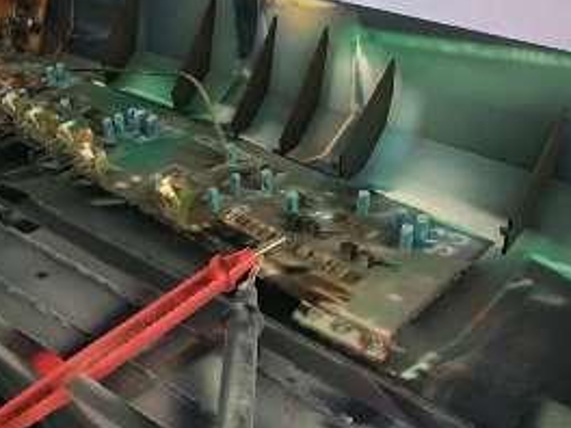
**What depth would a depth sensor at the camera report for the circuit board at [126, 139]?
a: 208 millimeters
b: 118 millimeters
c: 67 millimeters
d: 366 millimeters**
d: 366 millimeters

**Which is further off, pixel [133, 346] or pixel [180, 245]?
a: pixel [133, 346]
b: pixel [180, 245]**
b: pixel [180, 245]

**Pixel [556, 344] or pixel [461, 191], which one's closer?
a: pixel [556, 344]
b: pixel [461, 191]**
a: pixel [556, 344]

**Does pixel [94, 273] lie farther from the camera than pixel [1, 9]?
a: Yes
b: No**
b: No

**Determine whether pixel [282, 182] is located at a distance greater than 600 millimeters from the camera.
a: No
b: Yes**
a: No

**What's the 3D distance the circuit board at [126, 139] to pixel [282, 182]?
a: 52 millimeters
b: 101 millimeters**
b: 101 millimeters

